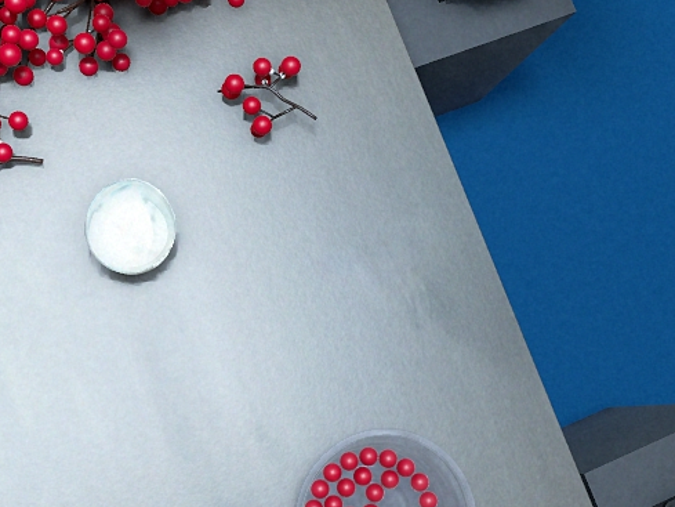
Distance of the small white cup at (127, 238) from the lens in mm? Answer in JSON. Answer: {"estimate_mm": 703}
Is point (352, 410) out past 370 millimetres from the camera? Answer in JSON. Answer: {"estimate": true}
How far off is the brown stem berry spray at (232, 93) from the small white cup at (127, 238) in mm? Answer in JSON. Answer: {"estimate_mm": 123}
